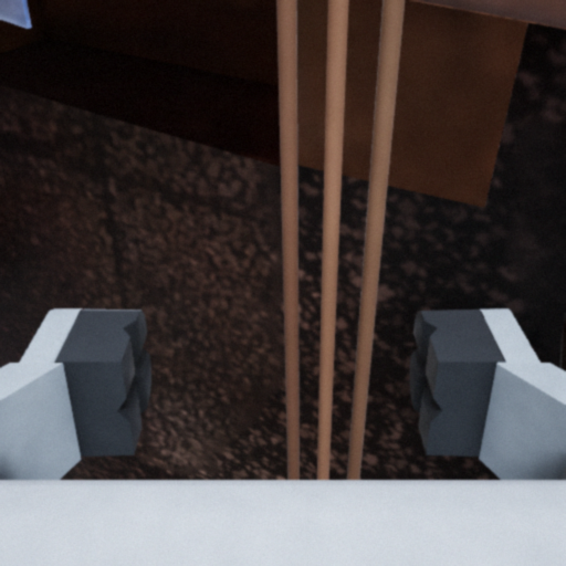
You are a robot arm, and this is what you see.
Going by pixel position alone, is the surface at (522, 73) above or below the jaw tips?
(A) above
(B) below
A
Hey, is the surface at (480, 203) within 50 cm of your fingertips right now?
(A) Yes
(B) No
A
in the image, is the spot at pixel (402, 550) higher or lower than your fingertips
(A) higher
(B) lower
B
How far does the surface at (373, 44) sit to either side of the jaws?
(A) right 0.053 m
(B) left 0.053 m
A
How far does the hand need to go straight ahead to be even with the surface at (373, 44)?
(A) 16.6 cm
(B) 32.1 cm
B
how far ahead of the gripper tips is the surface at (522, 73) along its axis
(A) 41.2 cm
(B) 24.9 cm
A
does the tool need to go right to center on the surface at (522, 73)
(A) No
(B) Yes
B
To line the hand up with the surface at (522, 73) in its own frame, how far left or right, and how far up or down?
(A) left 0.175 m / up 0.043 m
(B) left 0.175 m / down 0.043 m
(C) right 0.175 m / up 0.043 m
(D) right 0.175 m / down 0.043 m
D
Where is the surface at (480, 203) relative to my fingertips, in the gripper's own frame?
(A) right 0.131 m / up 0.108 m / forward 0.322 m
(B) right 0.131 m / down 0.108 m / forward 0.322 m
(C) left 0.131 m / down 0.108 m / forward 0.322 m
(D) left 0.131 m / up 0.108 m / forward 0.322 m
B
